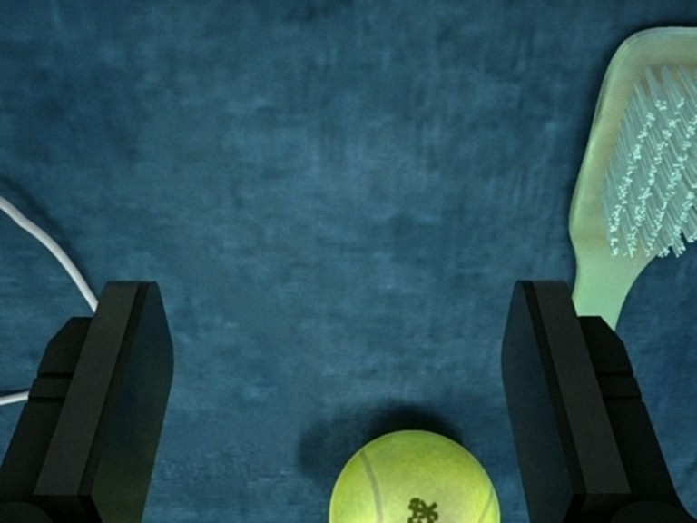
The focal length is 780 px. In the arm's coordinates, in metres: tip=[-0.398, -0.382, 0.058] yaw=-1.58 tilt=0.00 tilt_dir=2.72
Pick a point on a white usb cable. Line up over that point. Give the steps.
White usb cable: pixel (62, 259)
Going straight down, the gripper lands at: (341, 23)
Offset right in the image ≈ -0.088 m
Offset up in the image ≈ -0.077 m
Image right, in the arm's axes = (cos(yaw), sin(yaw)) = (cos(-1.58), sin(-1.58)) = (-0.009, -1.000)
Image up, in the arm's axes = (-sin(yaw), cos(yaw)) = (1.000, -0.009)
Move = offset right · image right + offset up · image up = -0.088 · (-0.009, -1.000) + (-0.077) · (1.000, -0.009) = (-0.076, 0.089) m
Target = tip + move = (-0.398, -0.382) + (-0.076, 0.089) = (-0.474, -0.293) m
Distance to move = √((-0.076)² + 0.089²) = 0.117 m
Lined up already (within 0.02 m)? 0.117 ≥ 0.02, so no
